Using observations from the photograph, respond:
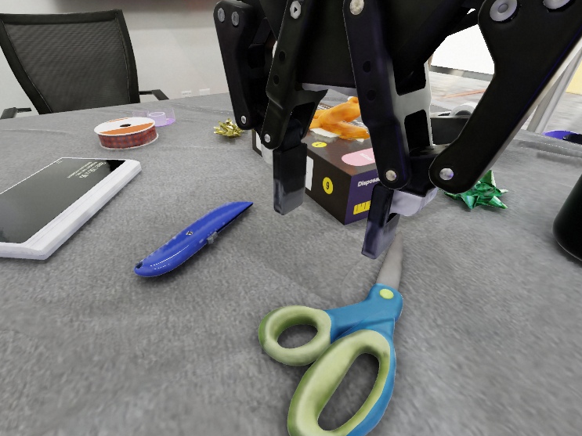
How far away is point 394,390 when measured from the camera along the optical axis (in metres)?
0.18

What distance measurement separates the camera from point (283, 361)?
180mm

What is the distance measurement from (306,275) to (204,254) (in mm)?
97

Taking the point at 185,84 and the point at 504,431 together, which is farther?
the point at 185,84

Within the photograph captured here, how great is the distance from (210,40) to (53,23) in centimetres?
86.3

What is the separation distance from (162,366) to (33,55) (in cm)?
144.0

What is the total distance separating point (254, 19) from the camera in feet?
0.44

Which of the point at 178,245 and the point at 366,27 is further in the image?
the point at 178,245

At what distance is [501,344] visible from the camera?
20.6cm

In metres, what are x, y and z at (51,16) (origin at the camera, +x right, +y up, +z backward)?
(-0.919, 0.772, -1.069)

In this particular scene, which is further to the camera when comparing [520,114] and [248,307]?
[248,307]

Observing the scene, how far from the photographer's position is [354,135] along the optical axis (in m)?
0.35

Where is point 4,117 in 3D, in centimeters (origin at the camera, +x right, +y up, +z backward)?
(-100.7, 35.1, -96.6)

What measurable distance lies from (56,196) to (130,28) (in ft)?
5.58

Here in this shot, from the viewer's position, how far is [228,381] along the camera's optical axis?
175mm

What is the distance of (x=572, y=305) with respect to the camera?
0.769ft

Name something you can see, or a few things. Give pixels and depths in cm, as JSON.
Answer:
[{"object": "round spool", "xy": [121, 135], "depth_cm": 46.1}, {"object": "blue utility knife", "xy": [187, 246], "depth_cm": 25.5}, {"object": "chair", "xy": [50, 70], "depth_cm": 109.5}]

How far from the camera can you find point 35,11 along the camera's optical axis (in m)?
1.34
